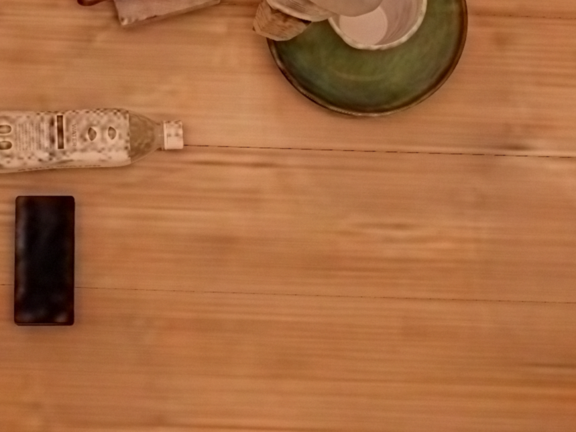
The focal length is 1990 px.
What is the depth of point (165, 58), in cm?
206.8
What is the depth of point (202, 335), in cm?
202.1
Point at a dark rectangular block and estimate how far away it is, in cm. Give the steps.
Position in the image: (47, 239)
Edges: (44, 196), (44, 326)
Size in pixels = 326 - 196 = 130 px
True size ≈ 13.0 cm
Depth = focal length × true size / size in pixels = 1990 × 13.0 / 130 = 199.0 cm
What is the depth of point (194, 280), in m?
2.03
